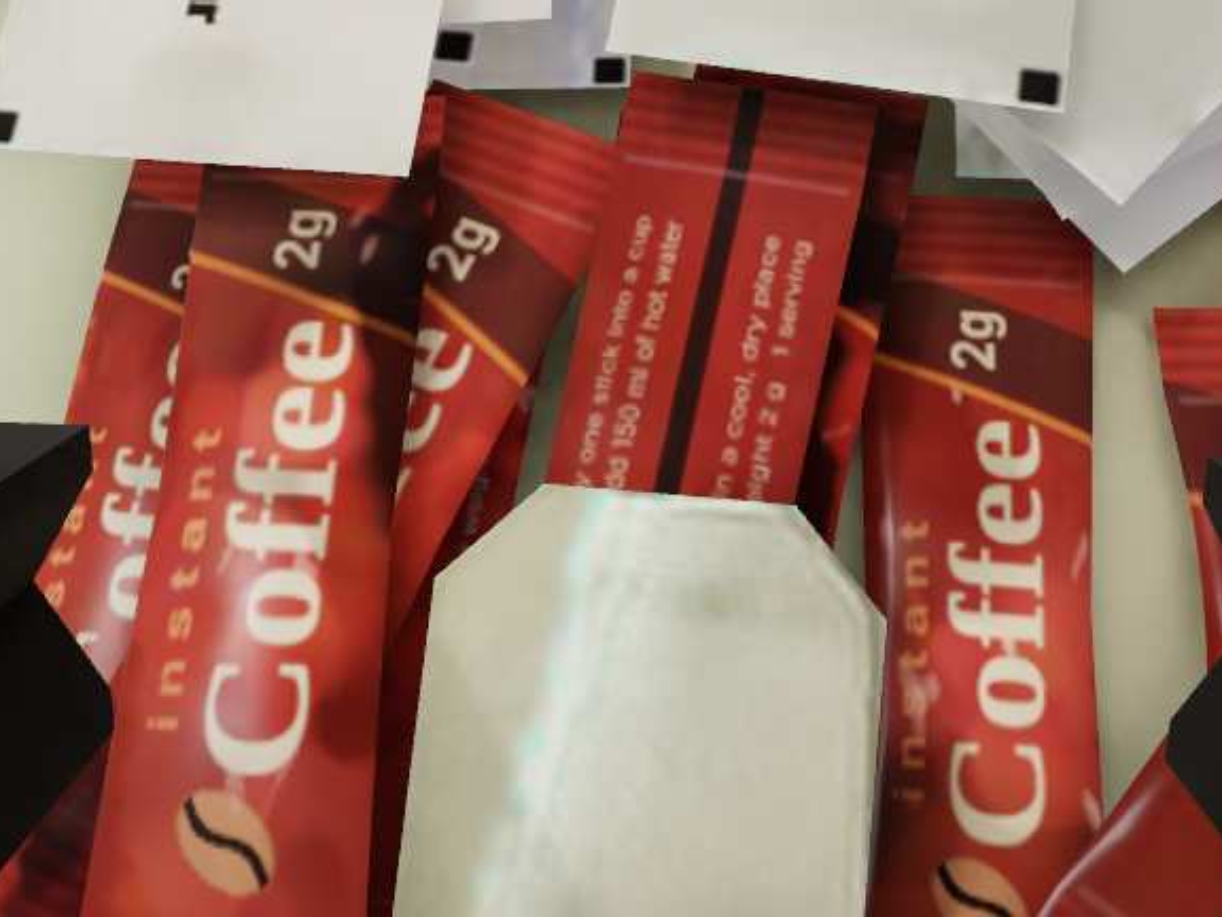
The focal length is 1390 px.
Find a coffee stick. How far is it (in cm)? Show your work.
Pixel: (696, 381)
Opposite edges: (589, 269), (833, 320)
Apparent span = √((833 − 589)² + (320 − 269)²) = 249 px
Actual span ≈ 2.4 cm
Distance from the camera = focal length × actual span ÷ apparent span = 1390 × 2.4 ÷ 249 = 13.4 cm
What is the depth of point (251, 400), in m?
0.133
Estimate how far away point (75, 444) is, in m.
0.086
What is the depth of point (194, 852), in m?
0.121
